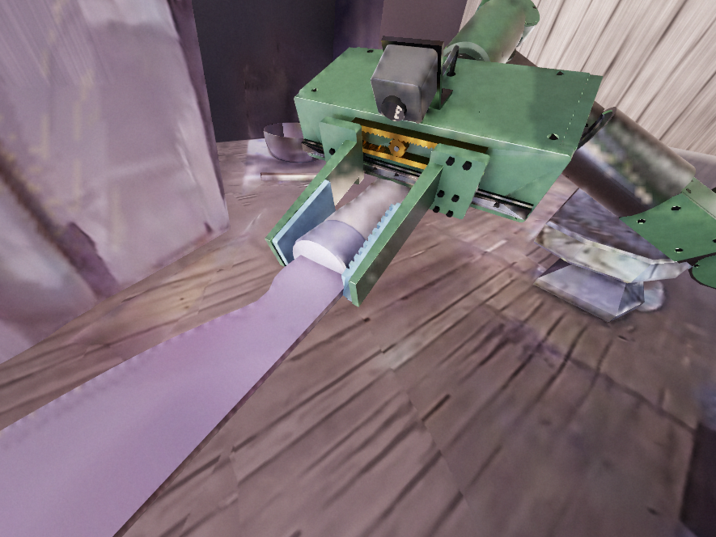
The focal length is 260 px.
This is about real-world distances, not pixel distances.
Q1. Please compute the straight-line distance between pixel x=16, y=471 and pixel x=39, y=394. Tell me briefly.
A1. ~32.5 centimetres

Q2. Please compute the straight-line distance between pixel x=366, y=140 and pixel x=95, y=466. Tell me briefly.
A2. ~18.2 centimetres

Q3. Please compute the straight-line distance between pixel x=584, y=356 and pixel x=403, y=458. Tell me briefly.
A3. ~30.6 centimetres

